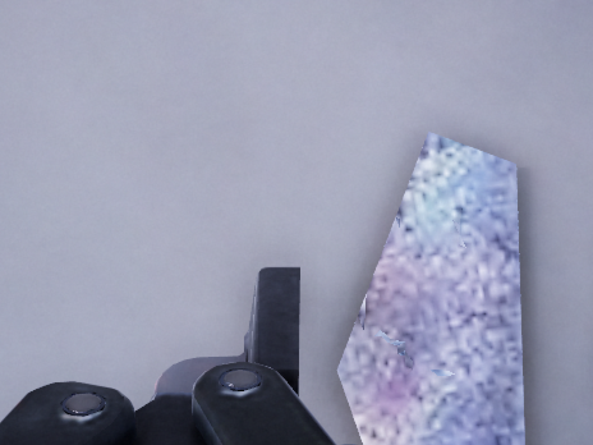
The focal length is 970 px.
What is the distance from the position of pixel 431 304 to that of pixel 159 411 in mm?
65

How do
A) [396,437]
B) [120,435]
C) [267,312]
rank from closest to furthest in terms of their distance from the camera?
[120,435] < [267,312] < [396,437]

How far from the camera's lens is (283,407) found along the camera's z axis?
0.112 metres

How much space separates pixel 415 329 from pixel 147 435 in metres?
0.067

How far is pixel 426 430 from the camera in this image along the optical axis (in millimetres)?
169

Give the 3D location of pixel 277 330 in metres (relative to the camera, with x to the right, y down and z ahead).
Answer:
(-0.003, 0.015, 0.137)

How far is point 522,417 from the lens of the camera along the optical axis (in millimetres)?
170

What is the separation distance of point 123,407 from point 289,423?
0.020m

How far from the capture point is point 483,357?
0.171m

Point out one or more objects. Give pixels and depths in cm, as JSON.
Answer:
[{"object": "speckled lavender shard", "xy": [401, 380], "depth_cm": 17.1}]

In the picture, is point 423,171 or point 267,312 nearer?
point 267,312

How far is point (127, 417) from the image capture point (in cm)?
11.3

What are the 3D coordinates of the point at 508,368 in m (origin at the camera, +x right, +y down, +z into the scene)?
(0.038, 0.026, 0.171)

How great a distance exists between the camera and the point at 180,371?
0.432ft

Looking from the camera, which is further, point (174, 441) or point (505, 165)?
point (505, 165)

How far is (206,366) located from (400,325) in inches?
1.92

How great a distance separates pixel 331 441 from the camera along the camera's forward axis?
0.348ft

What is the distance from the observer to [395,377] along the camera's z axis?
0.561ft
